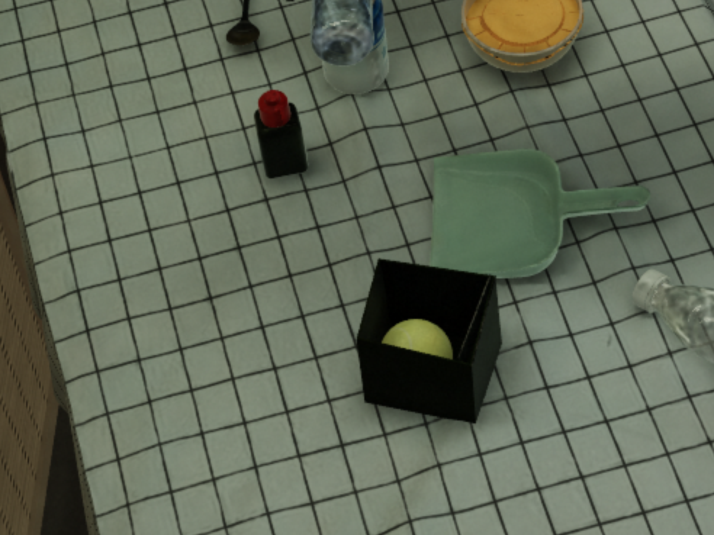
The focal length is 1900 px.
The estimated depth of the black box seen at 392,283 from the camera is 1.6 m.
The image puts the small black bottle seen at 276,147 at a depth of 1.8 m.
In camera coordinates, the green dustpan seen at 510,218 has a depth of 1.8 m.
In this image, the depth of the spot at pixel 411,357 is roughly 1.6 m.
